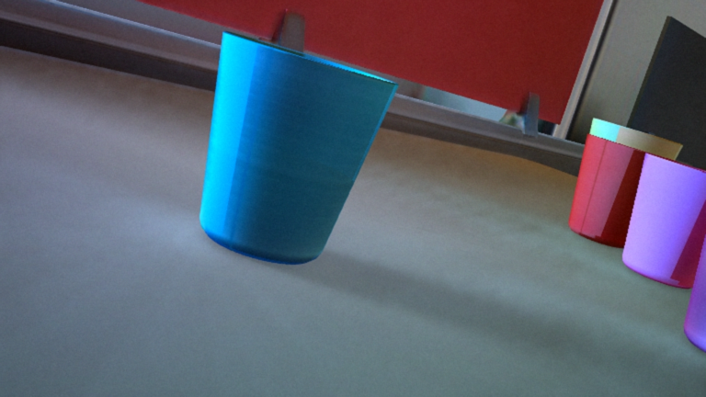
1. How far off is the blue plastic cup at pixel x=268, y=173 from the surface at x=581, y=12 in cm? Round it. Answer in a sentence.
From the surface at x=581, y=12 to the blue plastic cup at pixel x=268, y=173 it is 131 centimetres.
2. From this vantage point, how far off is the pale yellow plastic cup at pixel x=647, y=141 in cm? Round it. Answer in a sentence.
The pale yellow plastic cup at pixel x=647, y=141 has a depth from the camera of 61 centimetres.
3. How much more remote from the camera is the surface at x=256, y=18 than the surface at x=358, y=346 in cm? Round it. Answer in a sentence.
How much farther the surface at x=256, y=18 is than the surface at x=358, y=346 from the camera: 73 centimetres.
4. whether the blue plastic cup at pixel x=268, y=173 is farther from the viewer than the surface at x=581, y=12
No.
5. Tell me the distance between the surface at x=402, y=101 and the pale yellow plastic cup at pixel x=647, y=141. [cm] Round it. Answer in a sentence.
distance from the surface at x=402, y=101 to the pale yellow plastic cup at pixel x=647, y=141 is roughly 60 centimetres
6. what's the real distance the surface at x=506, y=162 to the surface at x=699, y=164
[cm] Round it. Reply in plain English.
Straight-line distance, the surface at x=506, y=162 to the surface at x=699, y=164: 116 centimetres.
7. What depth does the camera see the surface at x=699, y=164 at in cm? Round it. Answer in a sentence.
The distance between the lens and the surface at x=699, y=164 is 210 centimetres.
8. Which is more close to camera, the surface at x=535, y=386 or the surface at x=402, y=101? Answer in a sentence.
Weighing the surface at x=535, y=386 against the surface at x=402, y=101 for camera distance, the nearer is the surface at x=535, y=386.
